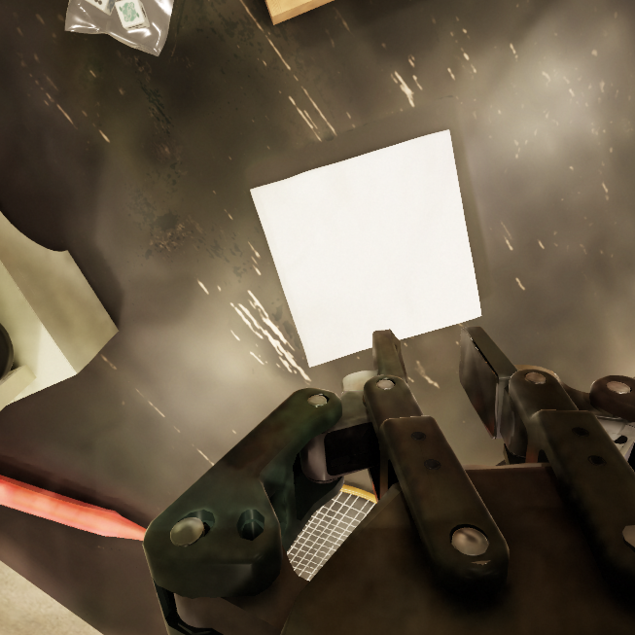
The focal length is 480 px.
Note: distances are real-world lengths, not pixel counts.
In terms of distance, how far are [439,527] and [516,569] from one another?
0.014 m

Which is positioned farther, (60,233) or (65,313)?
(60,233)

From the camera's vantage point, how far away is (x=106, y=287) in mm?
413

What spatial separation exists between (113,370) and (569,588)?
43.0 centimetres

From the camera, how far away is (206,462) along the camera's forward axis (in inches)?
18.79

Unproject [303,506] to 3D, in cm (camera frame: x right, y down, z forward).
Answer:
(-0.3, 4.7, 11.9)

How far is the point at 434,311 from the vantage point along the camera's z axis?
43.4 centimetres

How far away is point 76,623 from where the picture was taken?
1.037 m

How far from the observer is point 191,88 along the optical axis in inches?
14.37

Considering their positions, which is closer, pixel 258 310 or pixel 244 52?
pixel 244 52

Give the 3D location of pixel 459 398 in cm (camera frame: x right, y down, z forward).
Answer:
(13.8, 7.8, 46.7)

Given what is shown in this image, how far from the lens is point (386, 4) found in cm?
35.3

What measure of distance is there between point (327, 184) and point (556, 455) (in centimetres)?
33.0

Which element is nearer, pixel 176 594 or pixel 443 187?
pixel 176 594

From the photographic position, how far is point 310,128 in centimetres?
37.9

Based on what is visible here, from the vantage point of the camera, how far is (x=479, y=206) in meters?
0.406

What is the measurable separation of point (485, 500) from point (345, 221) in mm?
333
